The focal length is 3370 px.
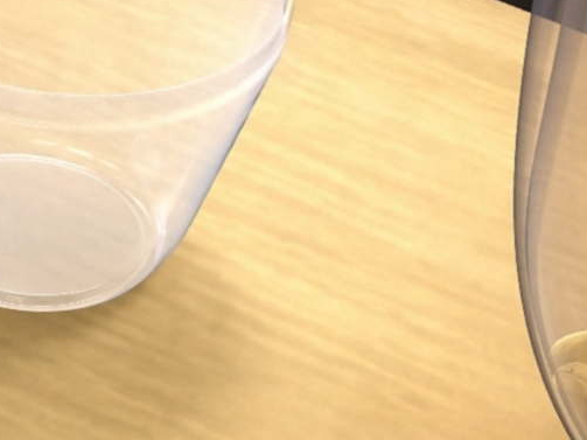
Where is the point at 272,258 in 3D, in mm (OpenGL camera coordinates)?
(-4, -8, -704)

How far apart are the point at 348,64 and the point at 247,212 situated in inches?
2.50

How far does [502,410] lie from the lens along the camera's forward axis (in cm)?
67.5

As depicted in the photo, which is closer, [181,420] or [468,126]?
[181,420]

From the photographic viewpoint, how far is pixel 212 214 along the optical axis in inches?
28.08

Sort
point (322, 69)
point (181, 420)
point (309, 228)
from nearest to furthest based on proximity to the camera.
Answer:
point (181, 420), point (309, 228), point (322, 69)

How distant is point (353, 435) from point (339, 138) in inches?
3.90

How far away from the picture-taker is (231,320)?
686 mm

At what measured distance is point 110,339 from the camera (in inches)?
26.61

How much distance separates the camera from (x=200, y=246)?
70.4 centimetres

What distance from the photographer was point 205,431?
2.158ft

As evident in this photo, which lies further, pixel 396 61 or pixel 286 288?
pixel 396 61

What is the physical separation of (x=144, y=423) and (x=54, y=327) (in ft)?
0.11

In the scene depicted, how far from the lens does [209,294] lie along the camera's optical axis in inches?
27.22

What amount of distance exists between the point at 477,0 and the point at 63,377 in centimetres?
17.6

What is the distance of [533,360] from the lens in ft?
2.26

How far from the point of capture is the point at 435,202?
2.387ft

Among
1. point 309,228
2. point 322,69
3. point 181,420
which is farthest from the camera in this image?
point 322,69

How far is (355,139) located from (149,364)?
94 mm

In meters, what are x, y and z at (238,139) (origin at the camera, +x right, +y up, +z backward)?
(-0.012, 0.018, -0.736)

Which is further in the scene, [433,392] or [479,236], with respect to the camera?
[479,236]

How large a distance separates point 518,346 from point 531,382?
0.01 m

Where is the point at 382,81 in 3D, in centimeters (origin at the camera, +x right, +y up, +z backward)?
(2.0, 3.1, -76.1)
